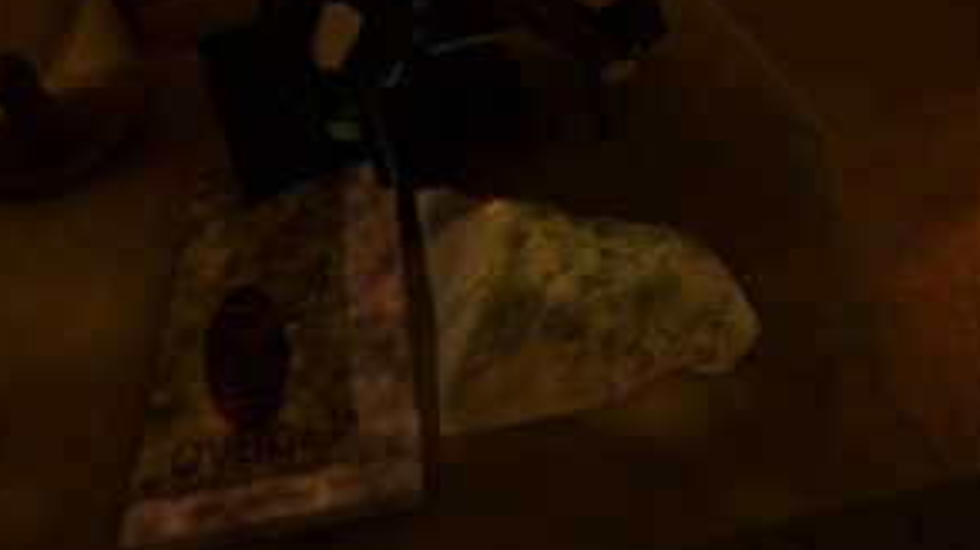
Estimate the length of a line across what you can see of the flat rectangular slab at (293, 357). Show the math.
True size ≈ 11.4 cm
Edge pixels: (157, 371), (412, 345)
Size in the image = √((412 − 157)² + (371 − 345)²) = 256 px
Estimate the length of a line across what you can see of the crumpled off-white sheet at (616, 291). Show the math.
True size ≈ 12.6 cm
Edge pixels: (436, 311), (731, 279)
Size in the image = √((731 − 436)² + (311 − 279)²) = 297 px
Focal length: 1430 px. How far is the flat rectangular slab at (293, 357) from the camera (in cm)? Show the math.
Distance from the camera = focal length × true size / size in the image = 1430 × 11.4 / 256 = 63.7 cm
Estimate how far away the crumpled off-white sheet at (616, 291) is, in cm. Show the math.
Distance from the camera = focal length × true size / size in the image = 1430 × 12.6 / 297 = 60.7 cm
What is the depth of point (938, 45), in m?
1.78
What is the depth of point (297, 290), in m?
0.65
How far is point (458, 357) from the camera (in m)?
0.58
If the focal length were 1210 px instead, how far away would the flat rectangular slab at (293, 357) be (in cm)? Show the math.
Distance from the camera = focal length × true size / size in the image = 1210 × 11.4 / 256 = 53.9 cm
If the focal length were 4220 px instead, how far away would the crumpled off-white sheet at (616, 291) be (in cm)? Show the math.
Distance from the camera = focal length × true size / size in the image = 4220 × 12.6 / 297 = 179.0 cm
